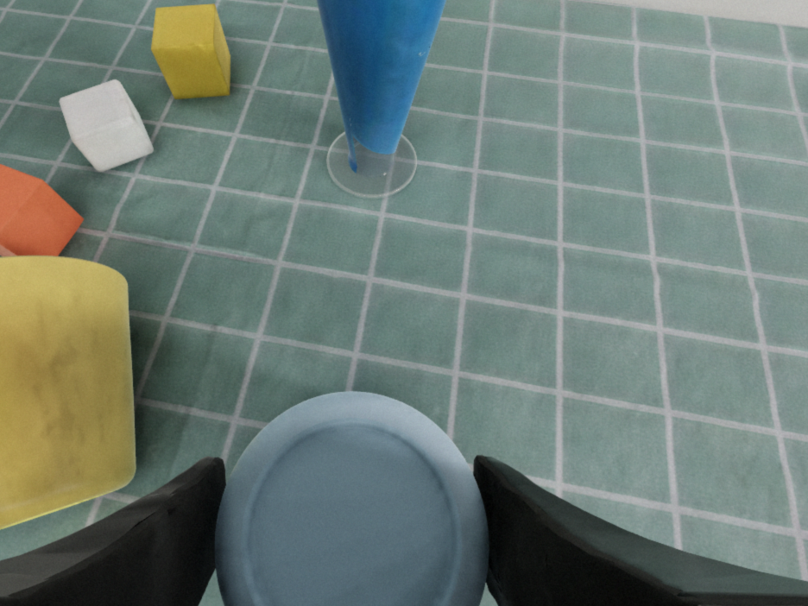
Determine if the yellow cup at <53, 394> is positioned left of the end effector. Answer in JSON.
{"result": true}
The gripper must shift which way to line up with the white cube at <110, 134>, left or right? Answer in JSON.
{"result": "left"}
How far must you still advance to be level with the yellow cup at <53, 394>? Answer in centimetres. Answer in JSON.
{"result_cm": 3.2}
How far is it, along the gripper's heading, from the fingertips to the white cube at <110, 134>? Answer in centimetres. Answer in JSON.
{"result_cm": 12.8}
